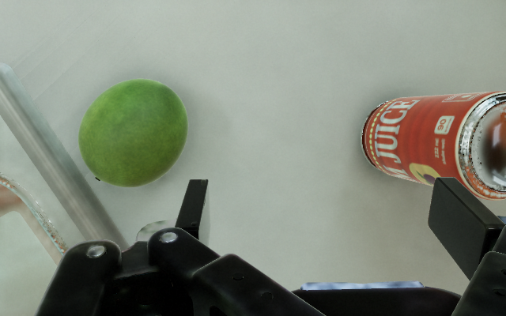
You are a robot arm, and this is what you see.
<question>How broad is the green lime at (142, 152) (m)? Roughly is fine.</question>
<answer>0.06 m</answer>
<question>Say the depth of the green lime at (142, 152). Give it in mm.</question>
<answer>216 mm</answer>
